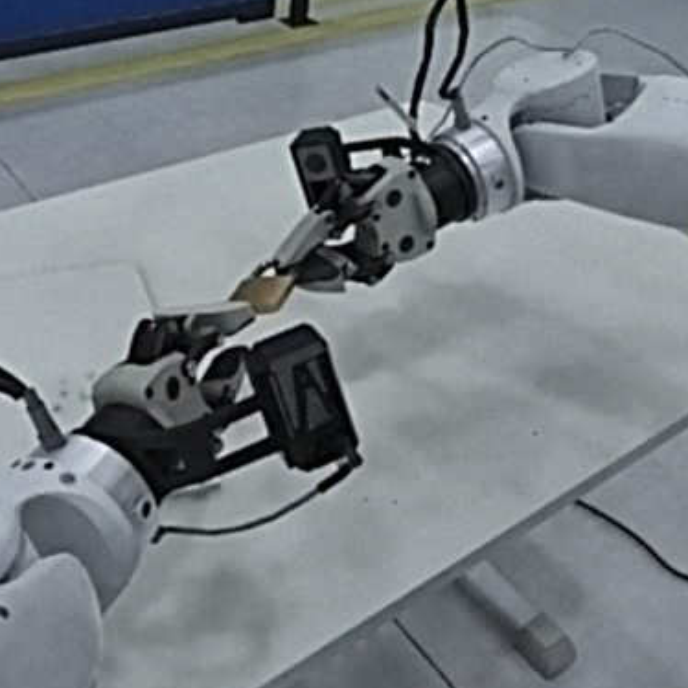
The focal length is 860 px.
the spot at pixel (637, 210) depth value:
0.648m
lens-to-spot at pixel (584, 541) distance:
1.456m
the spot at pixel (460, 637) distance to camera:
1.290m
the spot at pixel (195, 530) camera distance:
0.437m
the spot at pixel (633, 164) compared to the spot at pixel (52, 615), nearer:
the spot at pixel (52, 615)
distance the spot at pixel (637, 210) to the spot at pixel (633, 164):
0.037m
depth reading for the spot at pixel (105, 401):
0.453m
